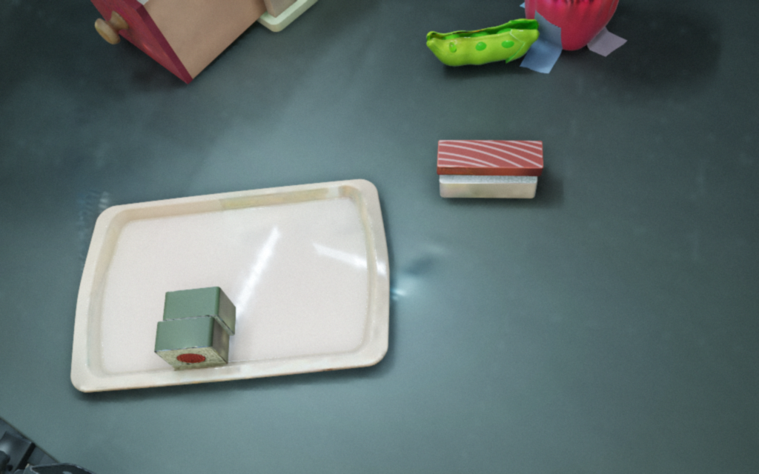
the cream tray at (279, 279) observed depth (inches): 19.1
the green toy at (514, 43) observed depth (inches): 21.2
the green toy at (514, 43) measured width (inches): 1.0
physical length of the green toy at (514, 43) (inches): 3.2
